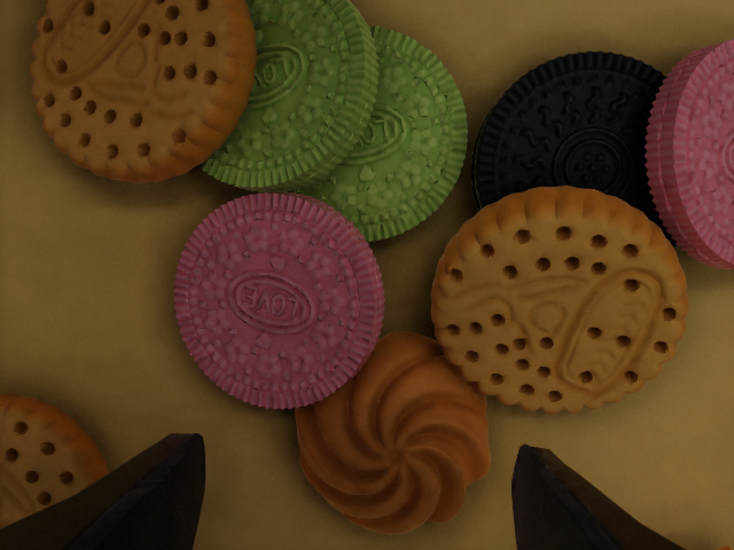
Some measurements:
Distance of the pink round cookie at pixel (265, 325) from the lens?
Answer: It's roughly 6.8 inches from the lens.
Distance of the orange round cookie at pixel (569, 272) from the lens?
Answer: It's roughly 6.1 inches from the lens.
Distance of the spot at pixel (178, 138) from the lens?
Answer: It's roughly 6.3 inches from the lens.
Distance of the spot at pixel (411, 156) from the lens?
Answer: It's roughly 6.9 inches from the lens.
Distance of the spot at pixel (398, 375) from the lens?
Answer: It's roughly 6.8 inches from the lens.
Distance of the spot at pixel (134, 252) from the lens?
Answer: It's roughly 7.3 inches from the lens.
